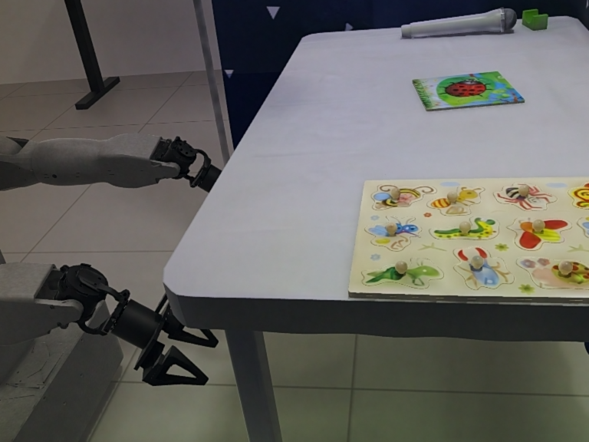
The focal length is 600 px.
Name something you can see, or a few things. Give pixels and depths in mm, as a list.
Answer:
- wooden insect peg puzzle board (509, 212): 644 mm

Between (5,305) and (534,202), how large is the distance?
0.694 m

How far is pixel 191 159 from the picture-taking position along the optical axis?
1275mm

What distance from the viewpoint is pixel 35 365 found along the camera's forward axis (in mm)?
1272

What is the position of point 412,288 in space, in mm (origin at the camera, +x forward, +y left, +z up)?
(552, -109, -63)

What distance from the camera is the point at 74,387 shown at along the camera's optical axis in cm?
131.0

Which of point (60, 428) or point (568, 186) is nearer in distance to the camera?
point (568, 186)

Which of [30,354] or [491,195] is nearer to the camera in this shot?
[491,195]

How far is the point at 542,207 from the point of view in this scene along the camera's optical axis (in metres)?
0.646

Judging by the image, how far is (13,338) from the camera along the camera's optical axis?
0.851 metres

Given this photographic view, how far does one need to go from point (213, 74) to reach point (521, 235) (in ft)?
4.132

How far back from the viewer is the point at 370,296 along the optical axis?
55.6 cm

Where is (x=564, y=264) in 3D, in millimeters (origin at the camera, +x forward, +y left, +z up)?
(539, -243, -39)

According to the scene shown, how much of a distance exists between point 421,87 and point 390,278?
54.3 centimetres

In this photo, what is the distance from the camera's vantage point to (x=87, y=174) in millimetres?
1292

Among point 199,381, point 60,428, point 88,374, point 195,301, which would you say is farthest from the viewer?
point 88,374

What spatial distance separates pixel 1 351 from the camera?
1239 mm

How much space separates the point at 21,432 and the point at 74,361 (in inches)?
8.06
